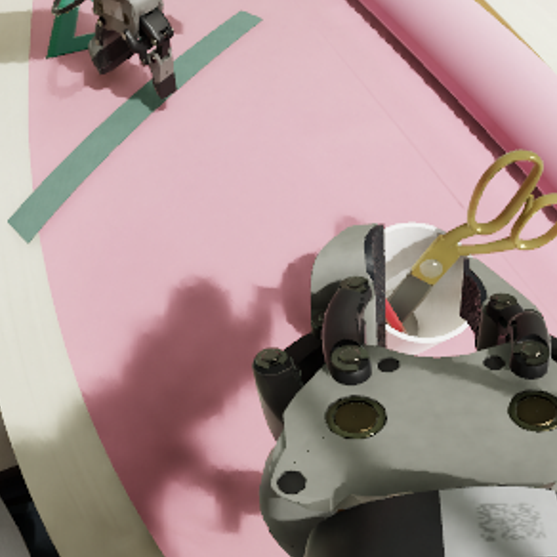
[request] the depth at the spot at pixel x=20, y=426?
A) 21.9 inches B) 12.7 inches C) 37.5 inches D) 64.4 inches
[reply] B
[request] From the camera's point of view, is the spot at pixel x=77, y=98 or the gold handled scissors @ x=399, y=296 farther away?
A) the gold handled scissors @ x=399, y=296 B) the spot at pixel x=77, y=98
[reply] B
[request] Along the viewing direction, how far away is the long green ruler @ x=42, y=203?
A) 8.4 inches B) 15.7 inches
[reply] B
